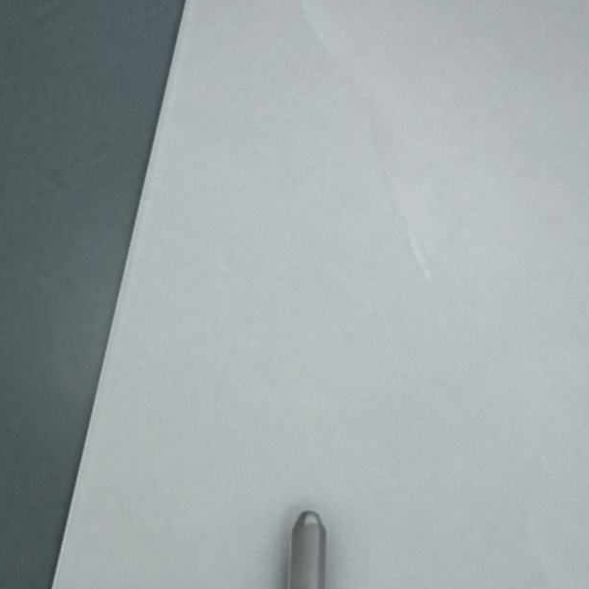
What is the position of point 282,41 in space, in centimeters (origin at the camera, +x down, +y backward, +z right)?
(-6.8, -27.0, -0.3)

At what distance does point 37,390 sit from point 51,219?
217 millimetres

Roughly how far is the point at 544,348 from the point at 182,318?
84mm

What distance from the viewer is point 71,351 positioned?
3.235ft

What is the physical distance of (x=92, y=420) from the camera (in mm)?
197

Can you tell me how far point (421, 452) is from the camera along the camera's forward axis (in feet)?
0.666

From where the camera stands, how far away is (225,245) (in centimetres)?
22.8

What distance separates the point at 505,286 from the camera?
0.761ft

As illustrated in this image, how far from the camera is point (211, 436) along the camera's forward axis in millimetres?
198

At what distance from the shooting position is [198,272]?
0.222 meters

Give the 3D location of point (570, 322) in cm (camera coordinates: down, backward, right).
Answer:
(0.7, -22.8, 6.6)

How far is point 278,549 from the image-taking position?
0.186m

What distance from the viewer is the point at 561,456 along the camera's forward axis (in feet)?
0.679

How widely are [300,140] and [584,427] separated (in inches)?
3.96

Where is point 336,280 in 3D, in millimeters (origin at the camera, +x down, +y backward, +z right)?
(-3, -226, 10)
